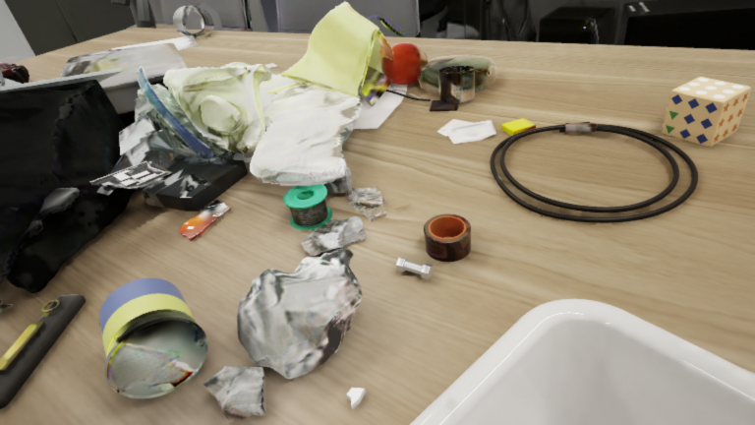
width (the pale green cloth near x=214, y=112)	9.2 cm
